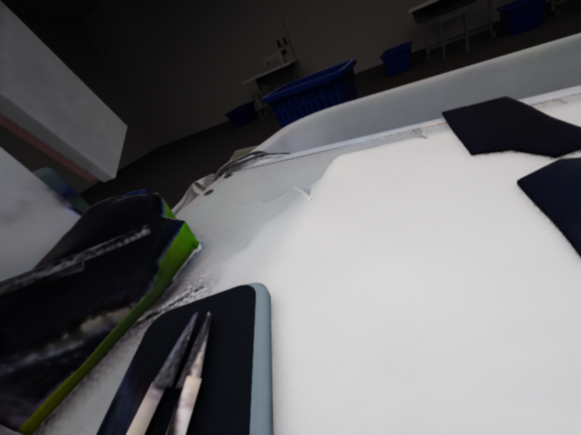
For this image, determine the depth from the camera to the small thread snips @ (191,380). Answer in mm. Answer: It's 106 mm away.
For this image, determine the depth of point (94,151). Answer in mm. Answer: It's 66 mm away.
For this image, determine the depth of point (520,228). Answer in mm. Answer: It's 132 mm away.
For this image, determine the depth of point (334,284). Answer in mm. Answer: It's 146 mm away.
